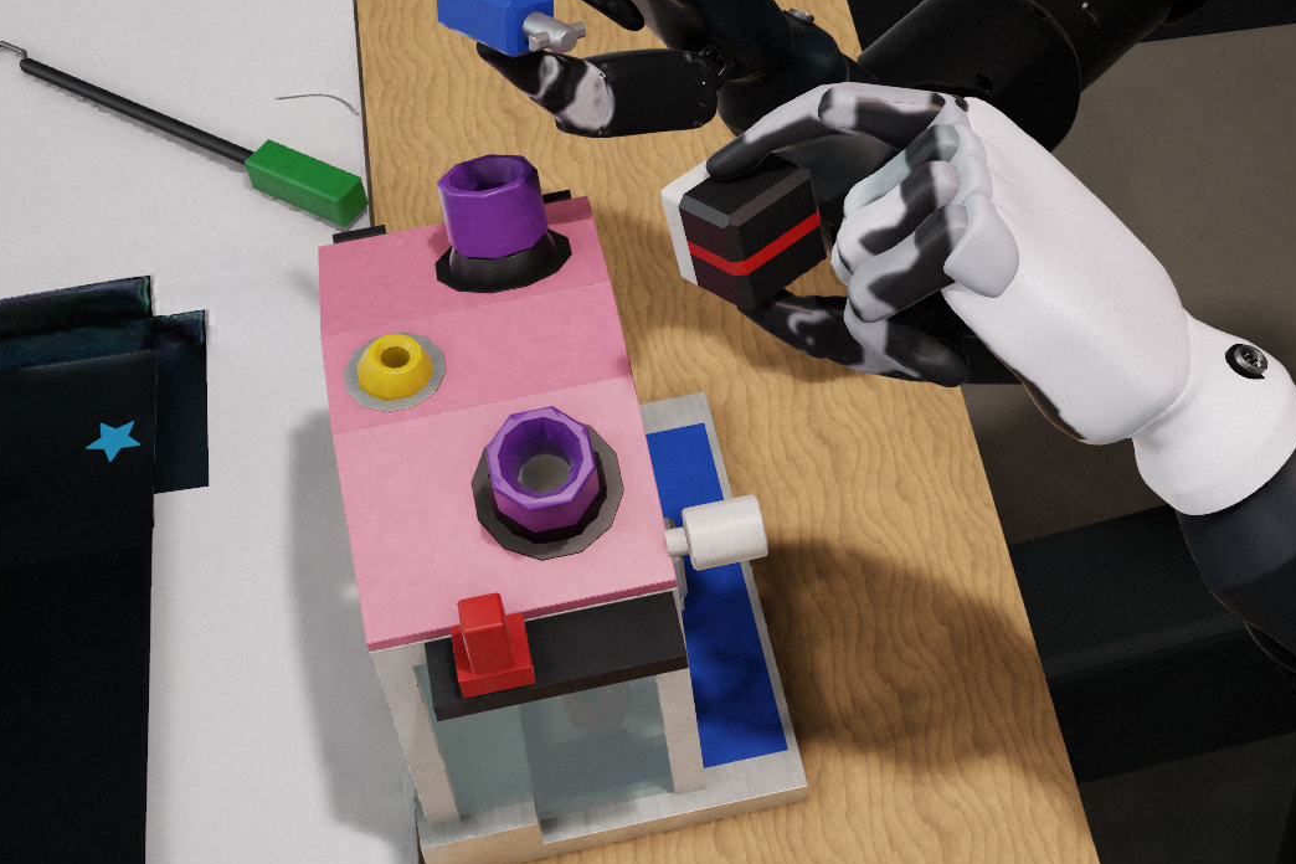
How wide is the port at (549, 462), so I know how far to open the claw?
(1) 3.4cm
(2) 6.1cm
1
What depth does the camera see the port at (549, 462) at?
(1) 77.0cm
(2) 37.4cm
1
